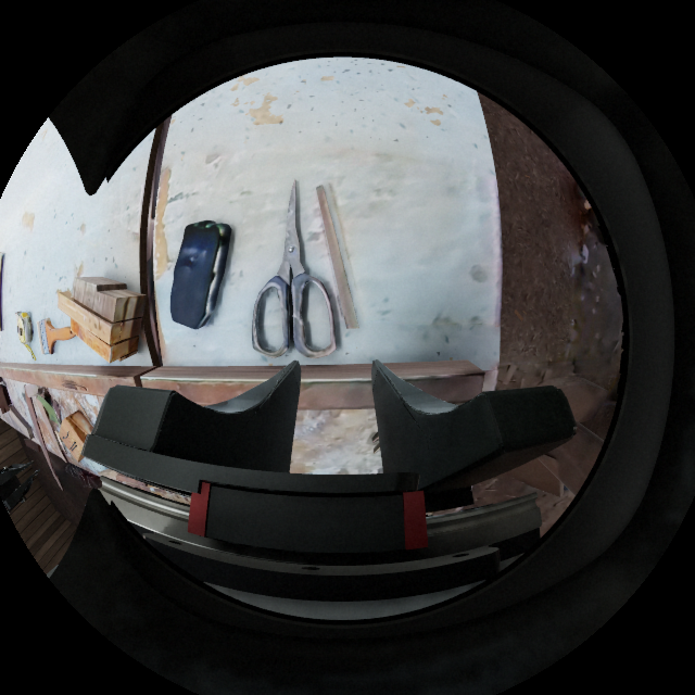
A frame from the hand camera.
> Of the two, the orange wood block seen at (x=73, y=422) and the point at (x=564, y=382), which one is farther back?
point at (x=564, y=382)
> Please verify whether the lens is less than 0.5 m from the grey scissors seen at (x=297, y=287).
Yes
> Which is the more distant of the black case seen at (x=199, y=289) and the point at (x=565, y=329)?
point at (x=565, y=329)
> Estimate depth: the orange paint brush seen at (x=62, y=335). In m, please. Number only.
0.256
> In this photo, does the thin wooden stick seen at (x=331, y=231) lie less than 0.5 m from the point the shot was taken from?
Yes
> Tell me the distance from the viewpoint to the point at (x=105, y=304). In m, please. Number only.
0.204
